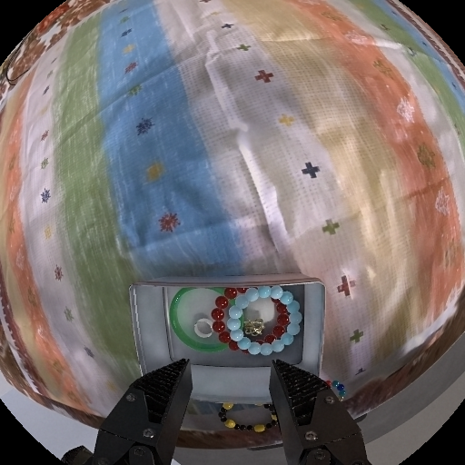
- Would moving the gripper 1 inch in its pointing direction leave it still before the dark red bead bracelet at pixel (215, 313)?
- yes
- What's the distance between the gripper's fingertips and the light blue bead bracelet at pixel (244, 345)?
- Distance from the fingertips to the light blue bead bracelet at pixel (244, 345): 1.9 inches.
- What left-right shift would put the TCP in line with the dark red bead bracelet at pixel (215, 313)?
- For the fingers to line up with the dark red bead bracelet at pixel (215, 313), the hand should shift 0.5 inches left.
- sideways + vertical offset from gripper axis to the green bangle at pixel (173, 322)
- The end effector points straight at the green bangle at pixel (173, 322) after shifting 2.3 inches left and 0.2 inches up.
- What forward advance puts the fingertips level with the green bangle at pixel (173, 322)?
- The green bangle at pixel (173, 322) lies ahead of the gripper tips, along the gripper axis, by 2.8 inches.
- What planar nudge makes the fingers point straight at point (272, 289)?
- Lining the jaws up with point (272, 289) requires a translation of 1.5 inches right and 1.8 inches up.
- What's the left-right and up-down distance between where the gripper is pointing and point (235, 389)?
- Lining up the fingers on point (235, 389) means moving them 0.2 inches right and 1.8 inches down.
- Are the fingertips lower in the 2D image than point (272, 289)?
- Yes.
